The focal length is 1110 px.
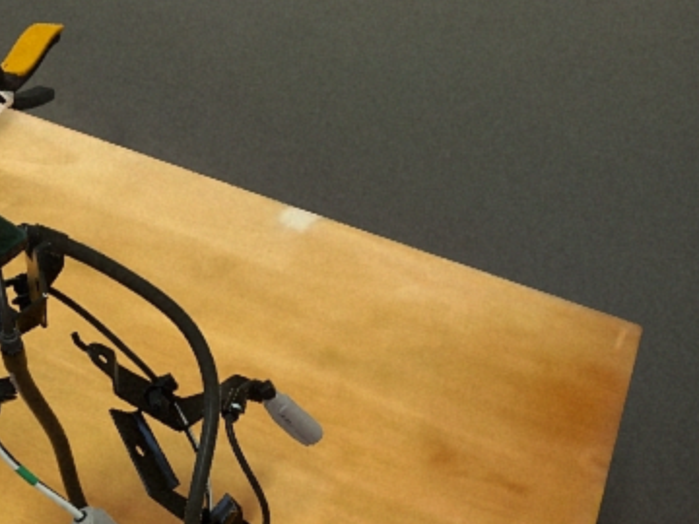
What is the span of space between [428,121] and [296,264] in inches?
12.86

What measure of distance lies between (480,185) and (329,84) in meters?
0.176

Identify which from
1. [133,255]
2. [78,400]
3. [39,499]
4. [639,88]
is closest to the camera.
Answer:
[39,499]

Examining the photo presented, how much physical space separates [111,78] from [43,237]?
0.738 meters

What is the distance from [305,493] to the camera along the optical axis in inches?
25.61

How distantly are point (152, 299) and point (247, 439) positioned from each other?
0.587 feet

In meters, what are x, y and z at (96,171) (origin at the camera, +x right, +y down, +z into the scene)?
(-0.194, -0.069, 0.843)

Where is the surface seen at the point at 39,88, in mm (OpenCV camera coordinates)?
(-284, -160, 1012)

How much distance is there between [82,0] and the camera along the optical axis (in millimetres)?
1149

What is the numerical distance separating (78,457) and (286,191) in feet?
1.918

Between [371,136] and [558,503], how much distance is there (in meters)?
0.518

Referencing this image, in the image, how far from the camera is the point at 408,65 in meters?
1.051

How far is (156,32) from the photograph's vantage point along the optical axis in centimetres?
113.6

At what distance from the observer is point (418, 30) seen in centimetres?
102.8

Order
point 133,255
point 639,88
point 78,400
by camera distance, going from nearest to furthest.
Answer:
point 78,400, point 133,255, point 639,88

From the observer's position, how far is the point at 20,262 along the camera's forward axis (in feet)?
2.475

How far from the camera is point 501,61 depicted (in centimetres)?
101.4

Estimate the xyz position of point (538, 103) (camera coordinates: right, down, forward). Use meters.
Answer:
(0.168, -0.141, 1.024)

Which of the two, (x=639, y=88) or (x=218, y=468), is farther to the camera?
(x=639, y=88)

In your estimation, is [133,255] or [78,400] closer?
[78,400]

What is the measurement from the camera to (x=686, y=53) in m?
0.950

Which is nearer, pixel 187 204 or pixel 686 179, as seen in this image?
pixel 187 204

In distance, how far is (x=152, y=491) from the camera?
1.752 feet
